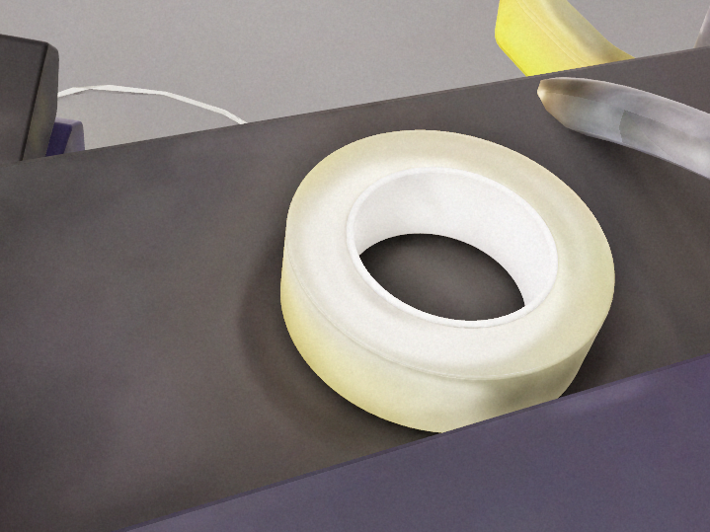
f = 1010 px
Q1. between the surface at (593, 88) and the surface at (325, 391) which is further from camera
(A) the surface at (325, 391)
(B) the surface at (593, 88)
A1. B

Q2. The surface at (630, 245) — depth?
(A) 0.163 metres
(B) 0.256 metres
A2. A

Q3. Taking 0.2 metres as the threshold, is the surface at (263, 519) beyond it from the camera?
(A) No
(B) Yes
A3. A

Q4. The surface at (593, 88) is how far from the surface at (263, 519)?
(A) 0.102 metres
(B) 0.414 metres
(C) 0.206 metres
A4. A

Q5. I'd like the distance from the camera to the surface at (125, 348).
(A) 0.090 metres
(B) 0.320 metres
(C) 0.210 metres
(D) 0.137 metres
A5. D

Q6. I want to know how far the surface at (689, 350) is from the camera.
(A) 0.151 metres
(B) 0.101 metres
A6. A

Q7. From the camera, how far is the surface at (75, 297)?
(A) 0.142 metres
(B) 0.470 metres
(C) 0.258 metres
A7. A

